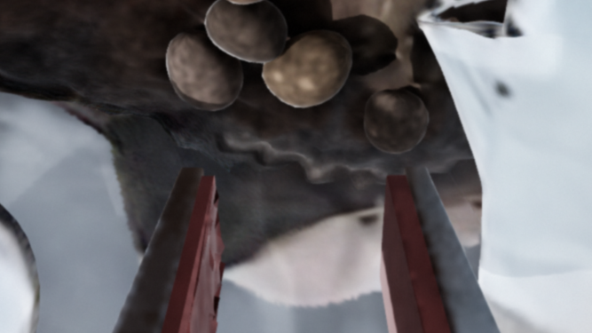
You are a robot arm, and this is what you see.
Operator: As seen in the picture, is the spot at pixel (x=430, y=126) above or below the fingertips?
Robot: above
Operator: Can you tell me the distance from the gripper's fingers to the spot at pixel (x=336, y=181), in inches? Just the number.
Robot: 2.5
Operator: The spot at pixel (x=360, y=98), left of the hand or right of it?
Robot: right
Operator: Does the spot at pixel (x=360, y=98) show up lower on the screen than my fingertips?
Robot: no
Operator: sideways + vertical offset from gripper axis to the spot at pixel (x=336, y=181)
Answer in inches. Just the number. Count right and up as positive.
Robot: [0.4, -1.1]
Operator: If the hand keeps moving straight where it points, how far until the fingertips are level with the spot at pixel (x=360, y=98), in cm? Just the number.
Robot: 4.0
